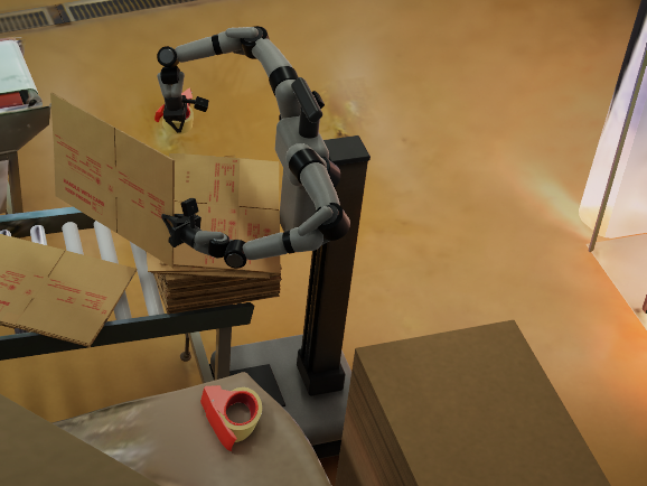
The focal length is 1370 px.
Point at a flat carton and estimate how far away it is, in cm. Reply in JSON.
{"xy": [246, 276], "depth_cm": 411.3}
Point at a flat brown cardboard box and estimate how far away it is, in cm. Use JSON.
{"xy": [19, 293], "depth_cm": 418.6}
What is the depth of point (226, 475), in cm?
341.0
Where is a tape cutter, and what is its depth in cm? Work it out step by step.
Position in the image: (216, 409)
Edges: (209, 423), (258, 395)
Apparent size = √((258 - 209)² + (423 - 395)²) = 56 px
True size ≈ 14.9 cm
Distance = focal length × true size / apparent size = 1370 × 14.9 / 56 = 364.5 cm
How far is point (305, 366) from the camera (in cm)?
476.3
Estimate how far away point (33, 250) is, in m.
4.337
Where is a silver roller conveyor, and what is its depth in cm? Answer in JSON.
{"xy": [133, 328], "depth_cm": 415.6}
